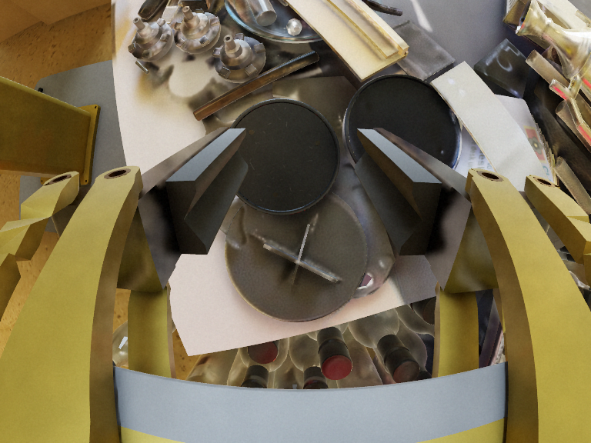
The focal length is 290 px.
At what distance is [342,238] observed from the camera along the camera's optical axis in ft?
0.622

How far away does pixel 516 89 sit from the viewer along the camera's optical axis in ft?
0.515

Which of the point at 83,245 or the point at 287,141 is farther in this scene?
the point at 287,141

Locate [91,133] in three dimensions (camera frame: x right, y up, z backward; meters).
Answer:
(-0.477, 0.207, -0.529)

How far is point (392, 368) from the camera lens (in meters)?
0.256

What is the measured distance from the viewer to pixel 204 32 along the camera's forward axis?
17.8cm

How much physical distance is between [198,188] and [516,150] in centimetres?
19.2

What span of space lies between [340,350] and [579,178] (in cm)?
28.2

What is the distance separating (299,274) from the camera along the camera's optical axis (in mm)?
192

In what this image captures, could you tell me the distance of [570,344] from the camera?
0.044 feet

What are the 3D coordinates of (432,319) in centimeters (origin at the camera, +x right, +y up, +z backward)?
(13.4, -9.6, -24.5)

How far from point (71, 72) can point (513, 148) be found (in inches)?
36.03

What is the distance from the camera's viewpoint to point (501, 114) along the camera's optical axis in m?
0.147

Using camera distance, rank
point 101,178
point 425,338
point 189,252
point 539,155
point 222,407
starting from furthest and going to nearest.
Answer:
1. point 425,338
2. point 539,155
3. point 189,252
4. point 101,178
5. point 222,407

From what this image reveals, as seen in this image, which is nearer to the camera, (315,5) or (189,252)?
(189,252)

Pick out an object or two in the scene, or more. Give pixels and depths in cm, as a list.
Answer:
- gold trophy cup (529, 18): 11.3 cm
- yellowish rectangular block (363, 46): 16.1 cm
- dark disc (300, 272): 19.2 cm
- round metal rotor (238, 53): 17.0 cm
- grey metal strip (500, 129): 14.7 cm

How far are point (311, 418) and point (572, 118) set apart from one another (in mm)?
244

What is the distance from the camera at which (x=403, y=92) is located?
0.509 ft
